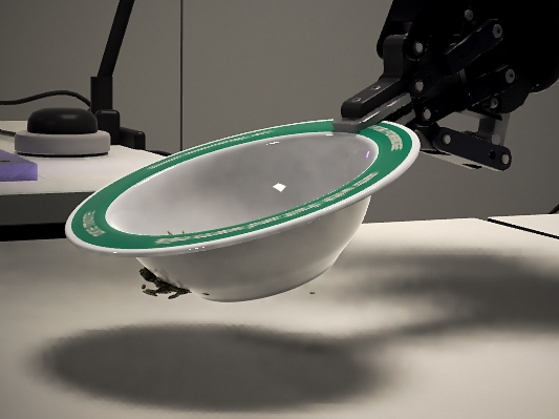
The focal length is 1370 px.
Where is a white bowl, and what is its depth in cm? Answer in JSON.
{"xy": [310, 177], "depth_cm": 68.3}
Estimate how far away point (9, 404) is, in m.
0.545
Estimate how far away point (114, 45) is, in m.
1.472
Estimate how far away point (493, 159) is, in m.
0.730
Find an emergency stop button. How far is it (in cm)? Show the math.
Position in the image: (69, 124)
Edges: (15, 132), (108, 132)
Span in pixels = 108 - 15 = 93 px
Physical span ≈ 9.0 cm
Distance = focal length × physical span / span in pixels = 1370 × 9.0 / 93 = 132.6 cm
